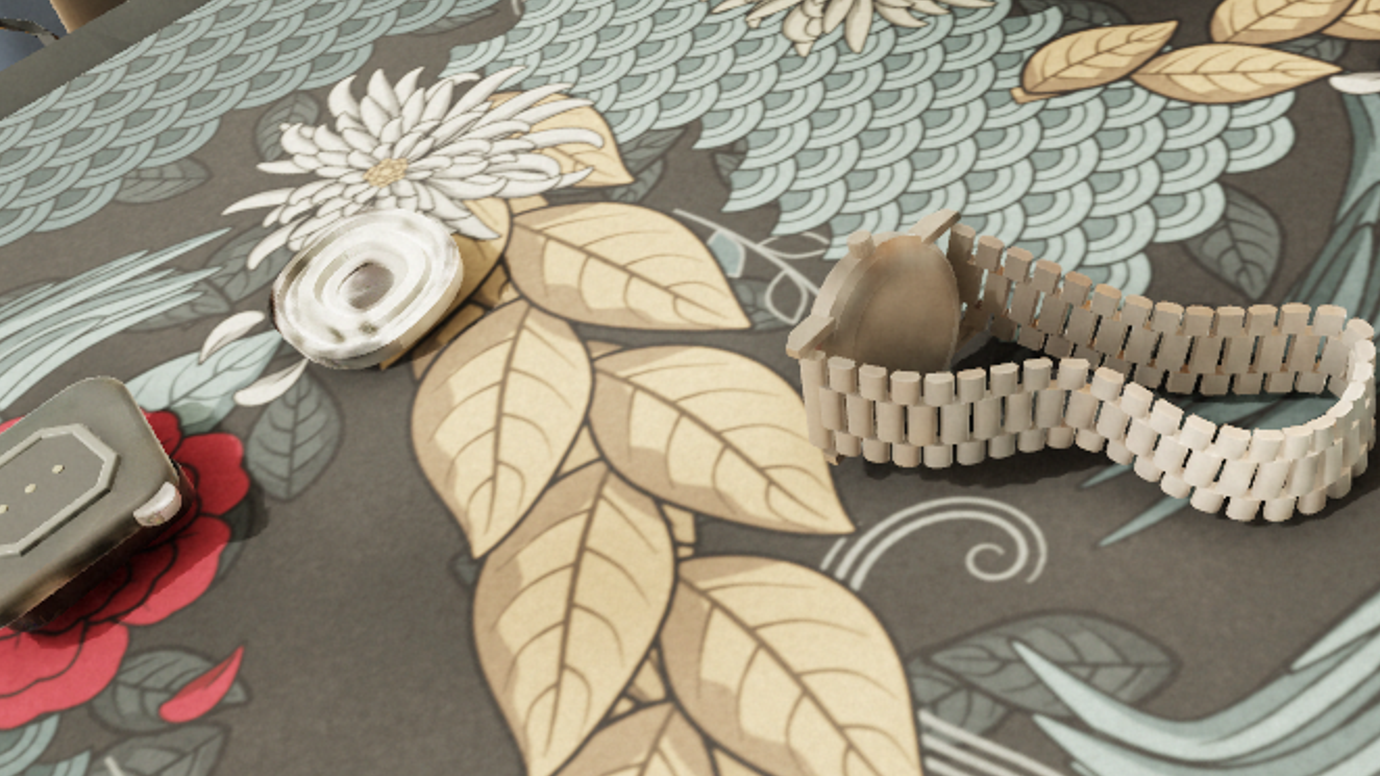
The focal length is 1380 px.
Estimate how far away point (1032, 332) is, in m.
0.21
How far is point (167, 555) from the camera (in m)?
0.23
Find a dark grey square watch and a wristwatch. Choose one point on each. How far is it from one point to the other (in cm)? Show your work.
Dark grey square watch: at (90, 464), depth ~ 22.3 cm
Wristwatch: at (878, 291), depth ~ 19.8 cm
Difference in the image plane ~ 12.7 cm
Depth difference = 22.3 - 19.8 = 2.5 cm
Straight-line distance = sqrt(difference in the image plane**2 + depth difference**2) = sqrt(12.7**2 + 2.5**2) = 12.9 cm
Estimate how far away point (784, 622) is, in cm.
19.7
